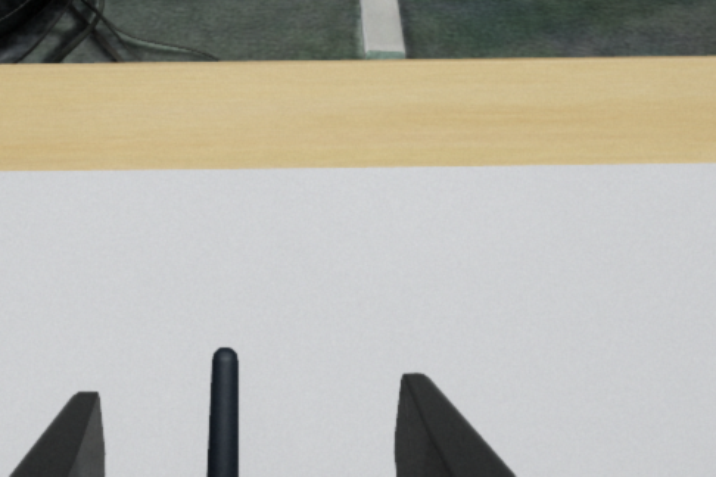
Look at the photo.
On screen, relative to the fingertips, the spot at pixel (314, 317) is higher.
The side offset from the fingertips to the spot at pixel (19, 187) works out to 3.2 inches left.
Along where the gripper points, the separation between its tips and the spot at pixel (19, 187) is 7.9 inches.
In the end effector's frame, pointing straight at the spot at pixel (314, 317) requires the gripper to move down.
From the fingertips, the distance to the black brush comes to 0.8 inches.
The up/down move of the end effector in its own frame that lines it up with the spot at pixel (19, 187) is 3.8 inches down.
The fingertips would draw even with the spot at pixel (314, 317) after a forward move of 5.6 inches.
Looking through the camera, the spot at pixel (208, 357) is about 11.5 inches away.
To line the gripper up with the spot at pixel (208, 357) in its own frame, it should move 0.4 inches left and 4.3 inches down.
